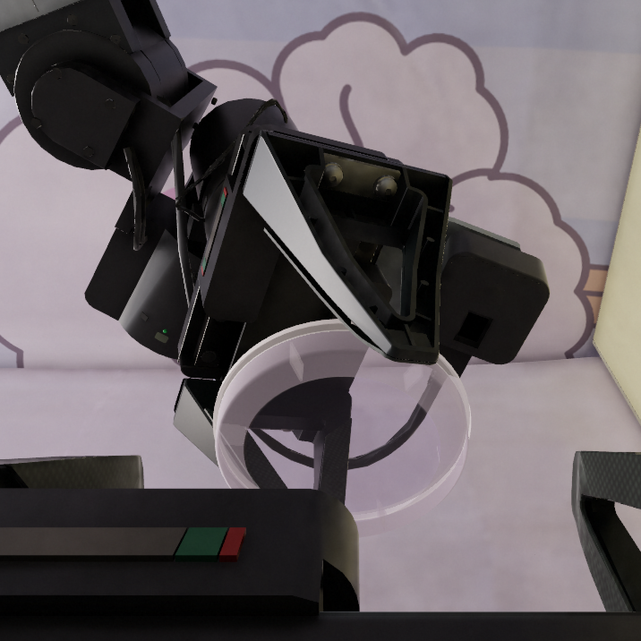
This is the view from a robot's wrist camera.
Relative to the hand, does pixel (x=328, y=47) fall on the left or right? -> left
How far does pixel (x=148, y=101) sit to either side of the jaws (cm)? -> left 8.5 centimetres
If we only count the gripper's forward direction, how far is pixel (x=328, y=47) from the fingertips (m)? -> 0.403 metres
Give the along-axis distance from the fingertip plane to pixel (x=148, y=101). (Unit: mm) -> 132 millimetres
